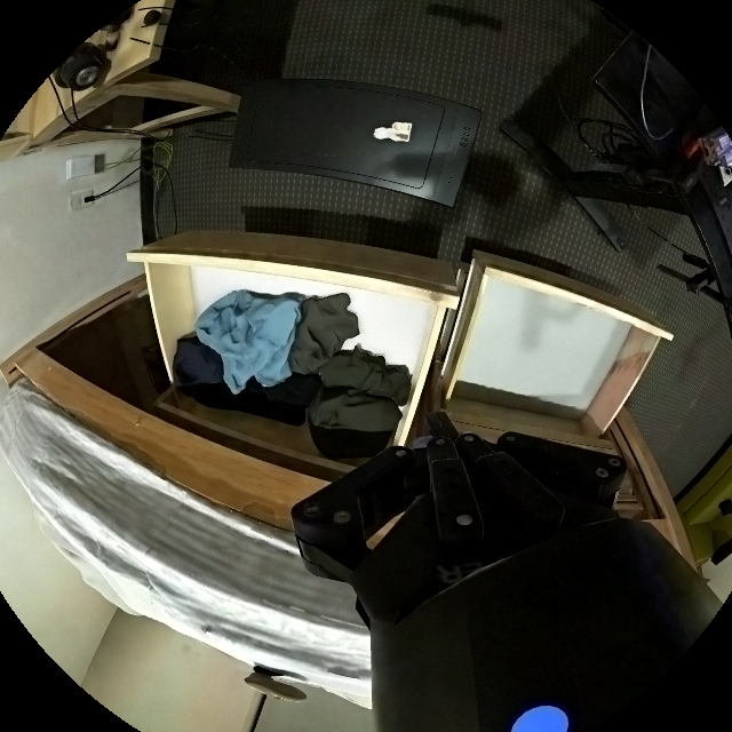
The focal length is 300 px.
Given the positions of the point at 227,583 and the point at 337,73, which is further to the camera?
the point at 337,73

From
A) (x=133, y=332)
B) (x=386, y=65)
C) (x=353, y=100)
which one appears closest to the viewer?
(x=353, y=100)

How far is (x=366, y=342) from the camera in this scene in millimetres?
627

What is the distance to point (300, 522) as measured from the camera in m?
0.079

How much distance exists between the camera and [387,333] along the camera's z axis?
0.605 m

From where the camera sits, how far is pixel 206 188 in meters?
1.009

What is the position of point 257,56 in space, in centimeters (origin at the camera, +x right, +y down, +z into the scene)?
(-42.8, -122.7, 65.0)

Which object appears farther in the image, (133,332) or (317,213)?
(133,332)

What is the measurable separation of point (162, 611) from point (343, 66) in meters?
1.531

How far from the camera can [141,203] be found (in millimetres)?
993

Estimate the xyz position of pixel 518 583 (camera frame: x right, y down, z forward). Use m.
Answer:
(0.022, 0.032, 0.031)

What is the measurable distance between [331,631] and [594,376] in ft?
3.362

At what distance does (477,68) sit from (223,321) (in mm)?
1156

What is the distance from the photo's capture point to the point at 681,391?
3.287 ft

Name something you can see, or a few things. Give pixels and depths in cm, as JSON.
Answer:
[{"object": "black box", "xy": [332, 124], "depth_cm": 47.0}, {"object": "olive cloth", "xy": [352, 402], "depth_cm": 61.7}, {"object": "mattress", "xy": [152, 546], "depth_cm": 30.5}, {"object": "light blue crumpled cloth", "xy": [257, 335], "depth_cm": 57.0}, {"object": "black garment", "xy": [299, 390], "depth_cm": 63.6}]

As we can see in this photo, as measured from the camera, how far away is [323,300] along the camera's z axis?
0.574 m

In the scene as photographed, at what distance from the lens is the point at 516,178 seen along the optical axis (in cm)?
79.5

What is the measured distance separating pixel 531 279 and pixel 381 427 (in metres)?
0.455
